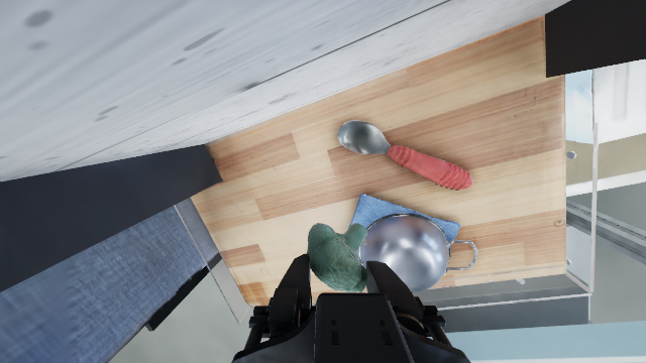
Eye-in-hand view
Q1. From the camera, how far is the blue cloth at (366, 211)? No need to be exact.
A1. 0.21 meters.

Q2. Find the depth of the spoon at (364, 140). No need to be exact.
A2. 0.20 meters.

Q3. What's the distance between the green toy vegetable at (346, 271) and the spoon at (364, 140)? No need to be exact.
A3. 0.12 meters.

Q4. What is the distance between the camera and the green toy vegetable at (346, 271)? No need to be exact.
A4. 0.13 meters.

Q5. What's the range from the camera to the spot at (530, 316)? No need to be exact.
A5. 0.43 meters.

Q6. Please verify whether the lens is less than 0.086 meters from the spot at (290, 282).
A6. Nope.

Q7. How far is the spot at (236, 328) from where the picture was taken? No need to be exact.
A7. 1.16 meters.

